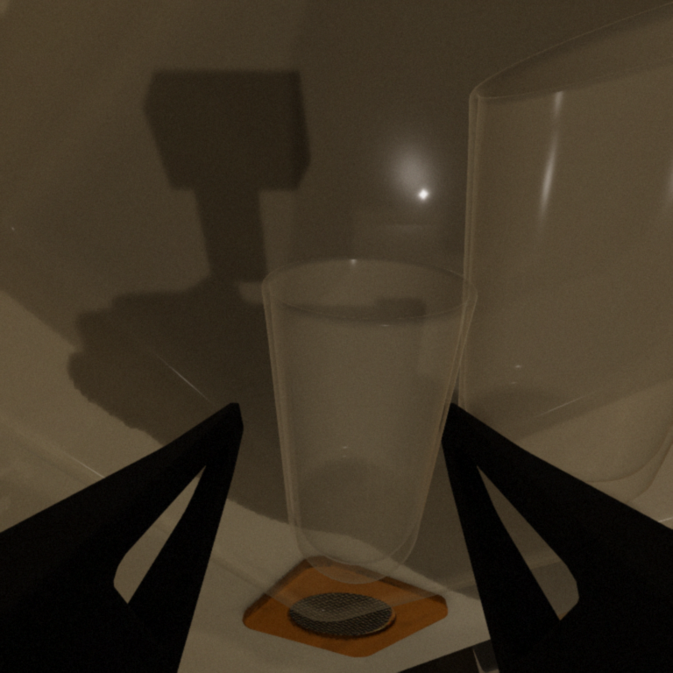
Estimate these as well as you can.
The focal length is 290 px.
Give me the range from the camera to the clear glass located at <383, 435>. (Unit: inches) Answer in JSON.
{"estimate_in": 3.1}
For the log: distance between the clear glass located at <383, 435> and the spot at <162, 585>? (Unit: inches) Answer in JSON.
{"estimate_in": 2.8}
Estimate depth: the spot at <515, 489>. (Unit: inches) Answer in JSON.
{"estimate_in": 2.6}
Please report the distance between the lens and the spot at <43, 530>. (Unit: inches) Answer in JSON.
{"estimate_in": 1.9}
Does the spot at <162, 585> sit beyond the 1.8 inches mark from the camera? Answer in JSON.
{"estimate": true}
